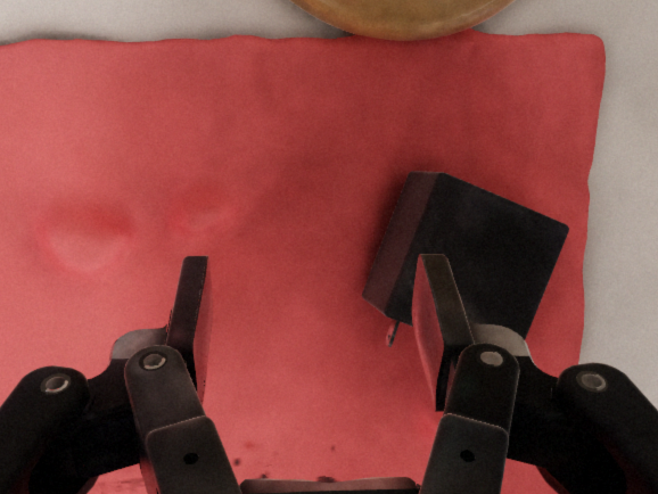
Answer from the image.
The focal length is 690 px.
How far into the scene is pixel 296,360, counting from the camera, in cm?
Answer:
About 28.1 centimeters from the camera.
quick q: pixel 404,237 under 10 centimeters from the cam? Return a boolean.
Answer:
false
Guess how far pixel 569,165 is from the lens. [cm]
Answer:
It's about 31.4 centimeters away.
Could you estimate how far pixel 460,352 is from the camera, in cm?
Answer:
Somewhere near 15.0 centimeters.
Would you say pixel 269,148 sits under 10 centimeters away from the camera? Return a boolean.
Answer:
false
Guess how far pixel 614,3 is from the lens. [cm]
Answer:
I'd estimate 31.5 centimeters.
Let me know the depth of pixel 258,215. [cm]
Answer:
Approximately 26.9 centimeters.
